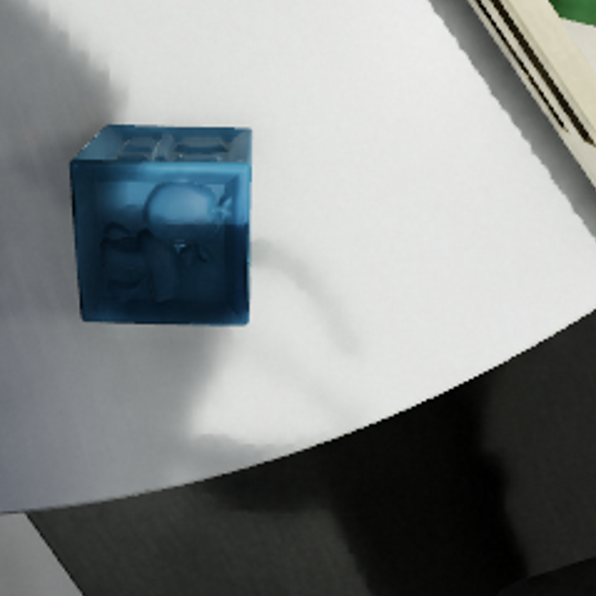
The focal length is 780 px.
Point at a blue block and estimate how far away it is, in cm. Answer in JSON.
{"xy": [133, 205], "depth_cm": 23.7}
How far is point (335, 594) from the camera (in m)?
1.308
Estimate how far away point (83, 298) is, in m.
0.244
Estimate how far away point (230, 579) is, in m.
1.294
